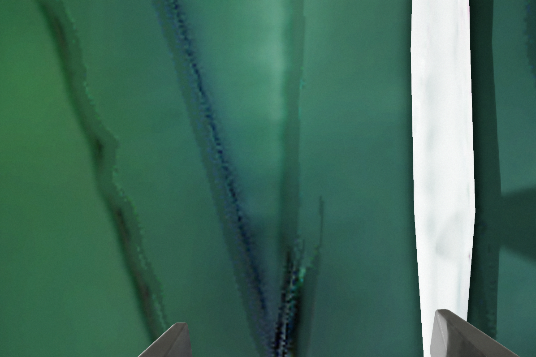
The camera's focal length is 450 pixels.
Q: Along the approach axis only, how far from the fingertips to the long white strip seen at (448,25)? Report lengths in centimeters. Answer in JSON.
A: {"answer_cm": 9.0}
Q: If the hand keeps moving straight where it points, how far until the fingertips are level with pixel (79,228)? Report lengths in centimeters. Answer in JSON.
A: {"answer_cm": 7.0}
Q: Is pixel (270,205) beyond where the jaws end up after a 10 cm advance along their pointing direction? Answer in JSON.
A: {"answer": false}
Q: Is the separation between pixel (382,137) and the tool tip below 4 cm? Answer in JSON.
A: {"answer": false}
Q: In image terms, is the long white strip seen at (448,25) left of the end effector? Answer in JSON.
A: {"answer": false}
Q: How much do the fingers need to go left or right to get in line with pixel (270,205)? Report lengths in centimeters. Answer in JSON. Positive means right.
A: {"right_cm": -1.2}
